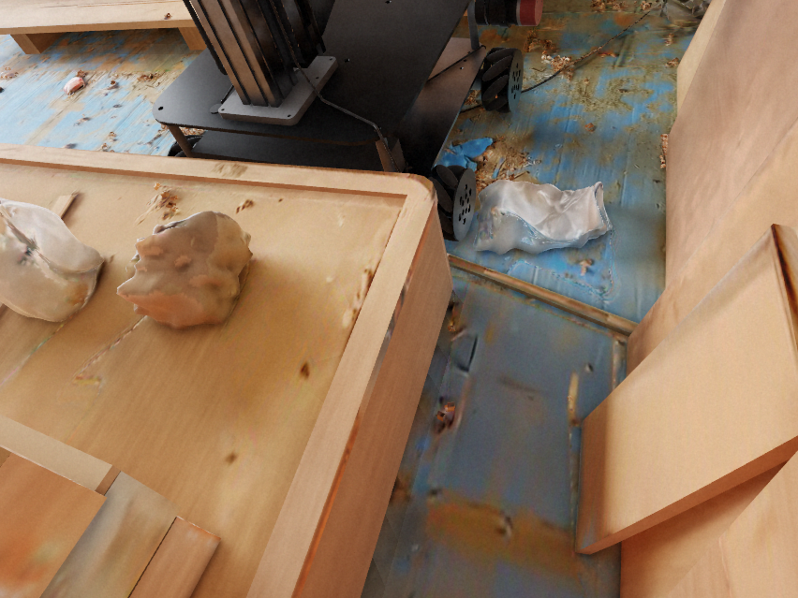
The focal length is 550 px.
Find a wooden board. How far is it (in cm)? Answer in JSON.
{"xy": [751, 399], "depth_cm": 45.6}
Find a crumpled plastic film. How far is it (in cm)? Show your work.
Position in the image: (554, 211)
Edge pixels: (476, 216), (608, 219)
Apparent span = √((608 - 476)² + (219 - 216)²) = 132 px
True span ≈ 24.6 cm
Depth = focal length × true span / apparent span = 550 × 24.6 / 132 = 102.5 cm
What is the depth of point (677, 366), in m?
0.598
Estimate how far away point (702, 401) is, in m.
0.530
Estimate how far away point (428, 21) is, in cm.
111.6
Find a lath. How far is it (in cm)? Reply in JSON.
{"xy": [627, 328], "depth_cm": 92.8}
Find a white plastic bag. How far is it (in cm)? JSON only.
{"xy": [7, 240], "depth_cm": 78.2}
